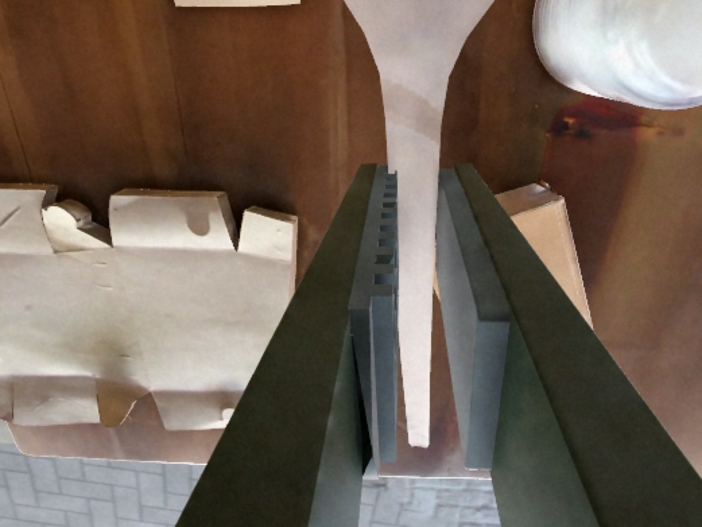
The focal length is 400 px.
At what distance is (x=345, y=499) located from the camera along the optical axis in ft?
0.117

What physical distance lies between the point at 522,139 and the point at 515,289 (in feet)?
0.876

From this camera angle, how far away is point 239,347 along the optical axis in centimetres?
37.3

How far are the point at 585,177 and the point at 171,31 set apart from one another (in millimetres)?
305

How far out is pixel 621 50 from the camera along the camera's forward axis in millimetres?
151

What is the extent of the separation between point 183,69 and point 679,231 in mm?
384

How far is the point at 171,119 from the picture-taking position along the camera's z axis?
29.4 centimetres

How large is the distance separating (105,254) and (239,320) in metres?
0.113

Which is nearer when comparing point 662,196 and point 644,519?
point 644,519

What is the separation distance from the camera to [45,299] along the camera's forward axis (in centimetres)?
36.9

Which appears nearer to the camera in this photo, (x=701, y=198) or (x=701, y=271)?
(x=701, y=198)

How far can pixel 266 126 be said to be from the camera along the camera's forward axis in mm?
286

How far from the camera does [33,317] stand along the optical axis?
1.242 ft

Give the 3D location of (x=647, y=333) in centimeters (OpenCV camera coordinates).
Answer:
(26.0, 6.0, 32.6)

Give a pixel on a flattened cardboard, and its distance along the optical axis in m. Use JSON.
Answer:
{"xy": [193, 322], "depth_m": 0.364}

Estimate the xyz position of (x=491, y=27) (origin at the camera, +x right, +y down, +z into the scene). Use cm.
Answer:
(9.1, -15.4, 23.3)

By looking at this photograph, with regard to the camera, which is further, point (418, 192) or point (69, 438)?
point (69, 438)

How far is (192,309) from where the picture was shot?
357 mm
